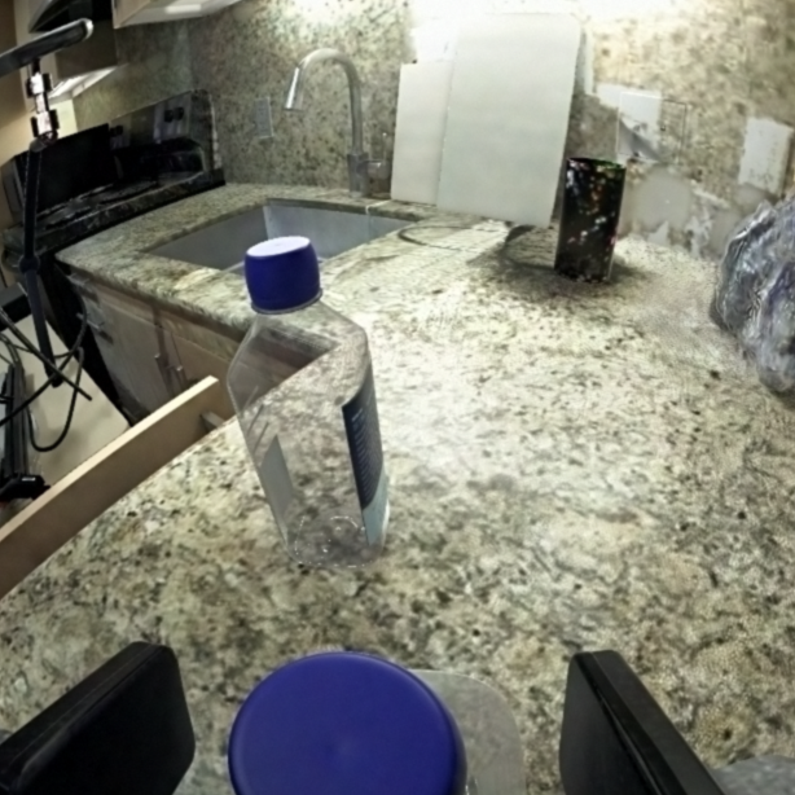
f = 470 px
Sighting down the gripper, is the clear bottle at (x=335, y=522) within 2 cm of that line?
no
How far ahead, along the approach direction, is the clear bottle at (x=335, y=522) from the gripper fingers (cm)? Just the number.
17.5
What forward advance puts the fingertips level with the spot at pixel (x=163, y=637) (cm)? Just the number.
16.6
To center the gripper on the spot at pixel (x=163, y=637), go left or right?
left
